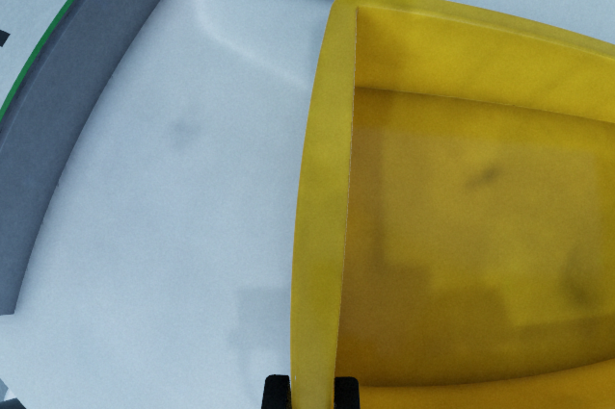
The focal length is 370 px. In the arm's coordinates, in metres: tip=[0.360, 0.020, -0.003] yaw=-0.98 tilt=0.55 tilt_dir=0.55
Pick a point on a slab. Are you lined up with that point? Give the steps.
Slab: pixel (12, 235)
Going straight down, the gripper lands at: (313, 353)
Gap right in the image ≈ -0.172 m
Gap up in the image ≈ 0.048 m
Image right, in the arm's axes = (cos(yaw), sin(yaw)) = (cos(-0.98), sin(-0.98)) = (0.557, -0.830)
Image up, in the arm's axes = (-sin(yaw), cos(yaw)) = (0.830, 0.557)
Move = gap right × image right + gap up × image up = -0.172 × (0.557, -0.830) + 0.048 × (0.830, 0.557) = (-0.056, 0.169) m
New position = tip + move = (0.360, 0.020) + (-0.056, 0.169) = (0.304, 0.189) m
Length of the move = √((-0.056)² + 0.169²) = 0.178 m
Lined up (within 0.02 m)? 0.178 ≥ 0.02, so no
